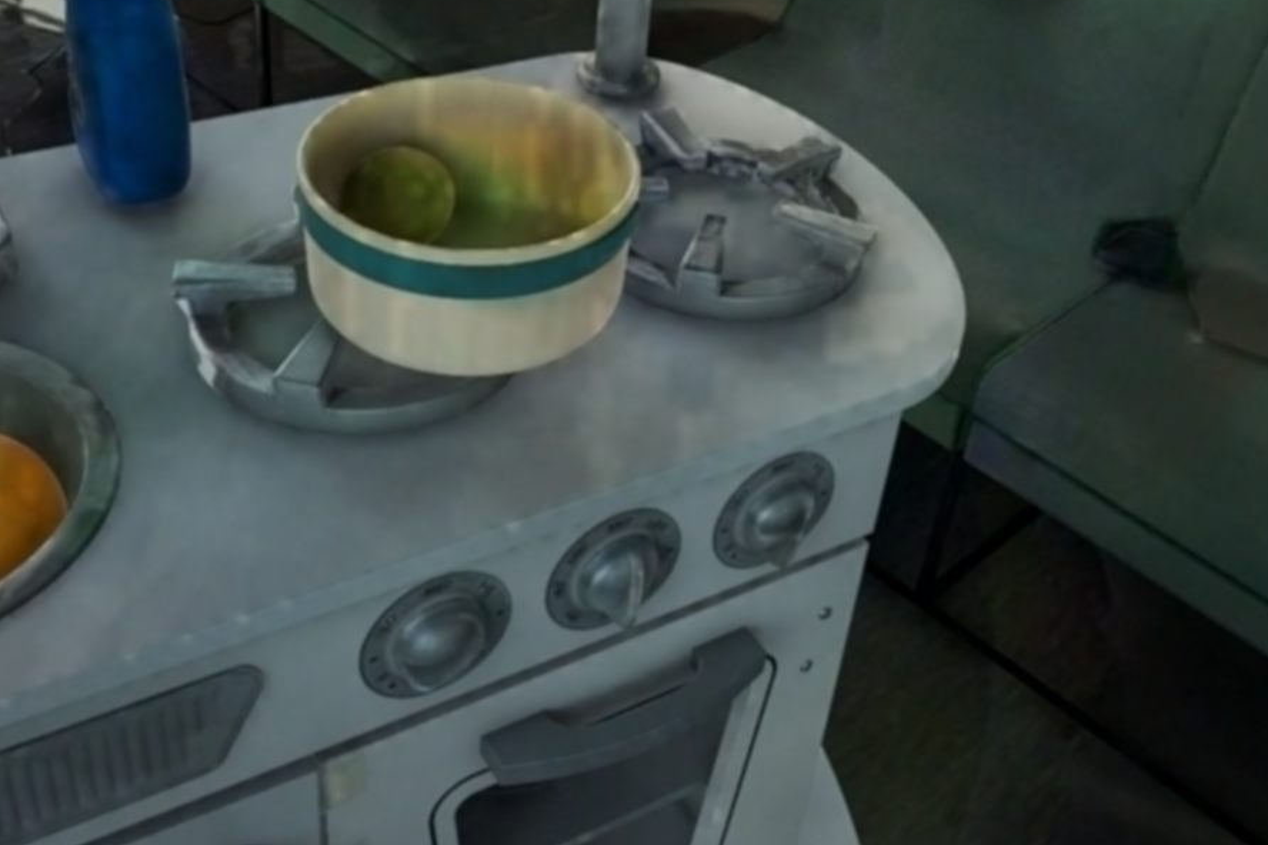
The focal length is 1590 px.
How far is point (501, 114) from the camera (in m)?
0.63
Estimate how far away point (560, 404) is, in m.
0.60
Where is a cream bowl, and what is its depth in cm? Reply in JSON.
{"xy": [567, 180], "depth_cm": 63.8}
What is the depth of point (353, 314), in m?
0.56
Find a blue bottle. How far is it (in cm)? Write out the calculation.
Location: (122, 112)
Endpoints: (69, 84), (184, 70)
Size in pixels = √((184 - 69)² + (84 - 70)²) = 116 px
Real size ≈ 4.9 cm
Distance = focal length × real size / size in pixels = 1590 × 4.9 / 116 = 67.2 cm
